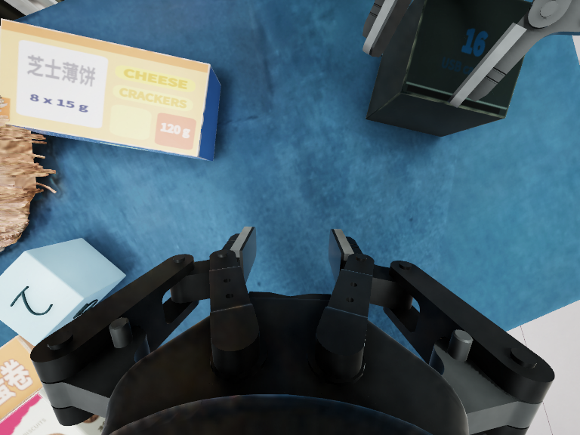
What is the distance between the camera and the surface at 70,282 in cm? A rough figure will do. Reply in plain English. Roughly 24cm from the viewpoint.
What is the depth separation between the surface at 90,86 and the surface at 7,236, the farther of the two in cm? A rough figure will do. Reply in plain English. Roughly 4cm.
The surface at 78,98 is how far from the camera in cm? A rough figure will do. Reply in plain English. Somewhere near 24cm.
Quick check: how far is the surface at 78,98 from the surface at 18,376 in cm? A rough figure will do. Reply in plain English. About 30cm, straight-line.
